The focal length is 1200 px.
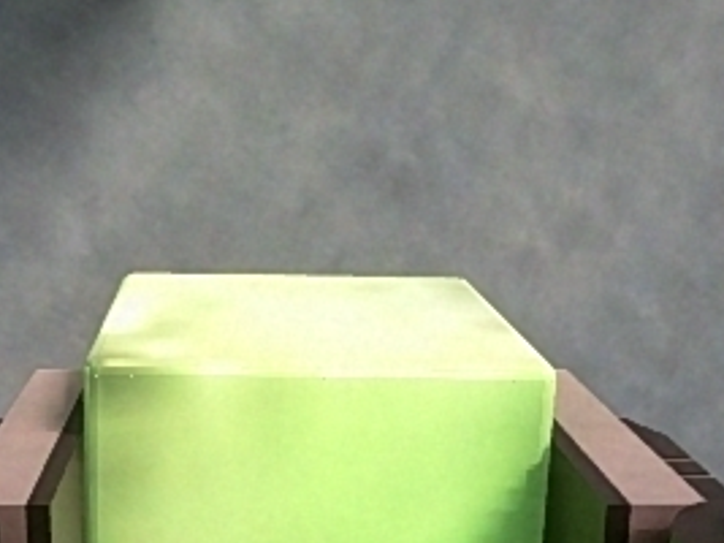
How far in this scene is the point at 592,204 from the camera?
197 mm

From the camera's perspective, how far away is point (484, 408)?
0.090 m

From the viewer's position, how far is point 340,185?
0.192 meters

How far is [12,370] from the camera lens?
0.191 m

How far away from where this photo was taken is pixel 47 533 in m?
0.075

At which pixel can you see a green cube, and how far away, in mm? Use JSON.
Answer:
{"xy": [405, 416], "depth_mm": 89}

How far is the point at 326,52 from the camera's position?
7.38 inches

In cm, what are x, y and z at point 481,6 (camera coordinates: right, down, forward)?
(1.8, -4.0, 18.9)

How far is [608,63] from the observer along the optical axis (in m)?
0.193

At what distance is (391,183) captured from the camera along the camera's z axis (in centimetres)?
19.2

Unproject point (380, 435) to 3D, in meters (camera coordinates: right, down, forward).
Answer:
(0.001, 0.012, 0.089)
